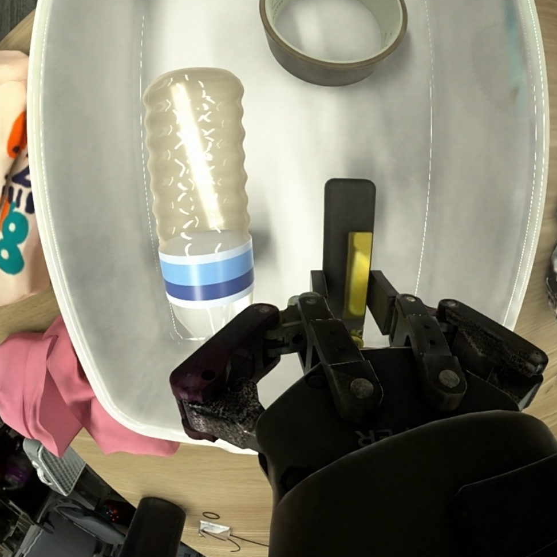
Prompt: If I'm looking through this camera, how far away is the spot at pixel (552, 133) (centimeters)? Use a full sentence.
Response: The spot at pixel (552, 133) has a depth from the camera of 16.4 cm.

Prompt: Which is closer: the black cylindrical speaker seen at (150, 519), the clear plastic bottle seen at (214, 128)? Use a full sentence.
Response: Between the black cylindrical speaker seen at (150, 519) and the clear plastic bottle seen at (214, 128), the one more in the foreground is the clear plastic bottle.

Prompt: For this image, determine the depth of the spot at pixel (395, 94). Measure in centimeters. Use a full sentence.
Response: The range from the camera to the spot at pixel (395, 94) is 17.2 cm.

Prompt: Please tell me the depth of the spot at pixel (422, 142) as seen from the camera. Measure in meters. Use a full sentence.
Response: Looking through the camera, the spot at pixel (422, 142) is about 0.184 m away.

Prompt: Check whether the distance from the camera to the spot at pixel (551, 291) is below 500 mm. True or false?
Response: true

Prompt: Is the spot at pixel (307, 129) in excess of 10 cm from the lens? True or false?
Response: true

